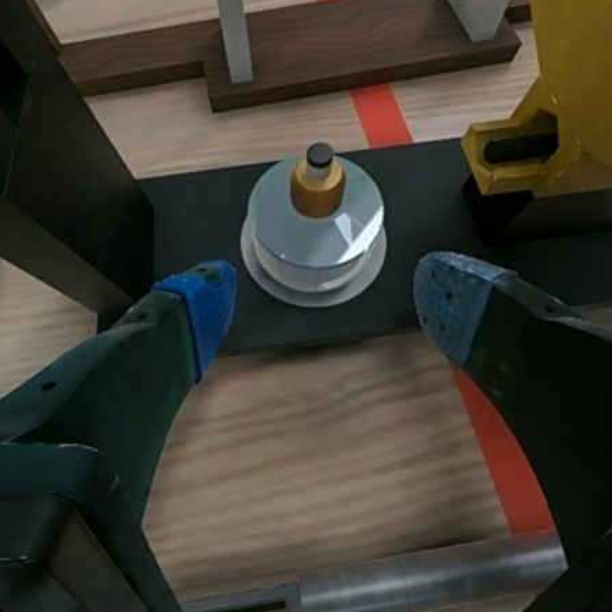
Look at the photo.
<question>Looking at this photo, what's the depth of the burner located at (x=304, y=230)?</question>
<answer>around 111 millimetres</answer>
<question>Which object lies further away from the lens, pixel (x=275, y=69) or pixel (x=19, y=600)?</question>
<answer>pixel (x=275, y=69)</answer>
<question>Along the viewing direction, how far away is pixel (x=464, y=117)?</question>
<answer>around 171 millimetres</answer>
<question>Tell me the distance between the burner located at (x=304, y=230) and pixel (x=275, y=69).</question>
<answer>around 106 millimetres</answer>
<question>What's the as-the-crow-flies distance from pixel (x=464, y=117) to pixel (x=603, y=274)?</question>
<answer>around 87 millimetres</answer>
<question>How far apart are pixel (x=127, y=380) and pixel (x=19, y=600) in real space, point to point?</question>
<answer>around 34 millimetres</answer>
